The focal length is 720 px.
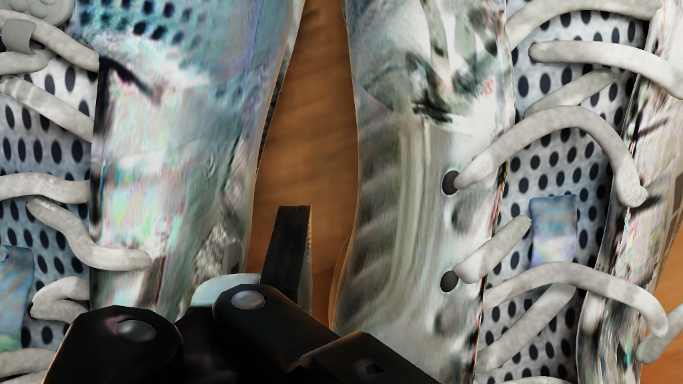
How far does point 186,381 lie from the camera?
4.26 inches

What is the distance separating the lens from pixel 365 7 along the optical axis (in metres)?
0.138

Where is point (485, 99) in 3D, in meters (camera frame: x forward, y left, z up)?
(0.125, -0.025, 0.016)

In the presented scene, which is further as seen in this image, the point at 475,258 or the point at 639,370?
the point at 639,370

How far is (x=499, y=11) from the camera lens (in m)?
0.122

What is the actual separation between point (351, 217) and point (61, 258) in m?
0.111

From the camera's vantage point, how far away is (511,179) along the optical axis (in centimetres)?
13.7

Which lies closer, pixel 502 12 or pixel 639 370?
pixel 502 12

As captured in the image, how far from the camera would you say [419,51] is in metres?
0.129

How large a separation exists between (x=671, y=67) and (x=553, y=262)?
40 mm

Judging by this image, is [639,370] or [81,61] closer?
[81,61]

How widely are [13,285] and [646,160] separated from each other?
0.126m

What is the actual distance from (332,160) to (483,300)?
0.349 feet

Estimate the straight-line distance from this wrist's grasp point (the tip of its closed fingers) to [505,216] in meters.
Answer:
0.029

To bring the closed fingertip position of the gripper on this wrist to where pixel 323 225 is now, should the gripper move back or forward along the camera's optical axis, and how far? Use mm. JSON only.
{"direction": "forward", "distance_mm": 70}

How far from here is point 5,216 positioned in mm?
142

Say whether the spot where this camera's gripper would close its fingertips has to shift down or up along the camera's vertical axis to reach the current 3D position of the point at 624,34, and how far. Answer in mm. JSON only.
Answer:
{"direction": "up", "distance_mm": 36}

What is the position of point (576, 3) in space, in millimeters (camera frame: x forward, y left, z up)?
(122, -40, 32)

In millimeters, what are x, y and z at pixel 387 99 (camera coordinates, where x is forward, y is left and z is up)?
(136, -9, 18)

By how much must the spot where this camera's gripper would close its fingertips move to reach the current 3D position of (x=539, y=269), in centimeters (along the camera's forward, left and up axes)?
(-4.0, -0.1, -0.7)

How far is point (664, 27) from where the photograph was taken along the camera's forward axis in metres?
0.127

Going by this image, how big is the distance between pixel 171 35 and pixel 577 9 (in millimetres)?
75

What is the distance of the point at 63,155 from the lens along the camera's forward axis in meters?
0.138

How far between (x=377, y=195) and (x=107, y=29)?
2.37 inches

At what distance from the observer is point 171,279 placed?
14.3 cm
